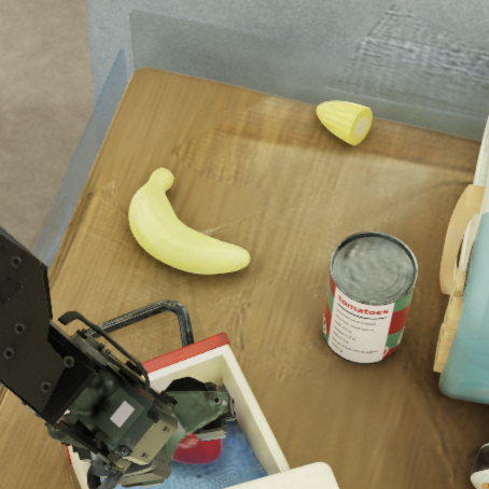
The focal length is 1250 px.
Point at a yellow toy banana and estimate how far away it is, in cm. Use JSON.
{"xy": [200, 248], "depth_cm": 88.4}
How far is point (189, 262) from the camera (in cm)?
88.4
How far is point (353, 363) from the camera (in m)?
0.858
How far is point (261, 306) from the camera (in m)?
0.886
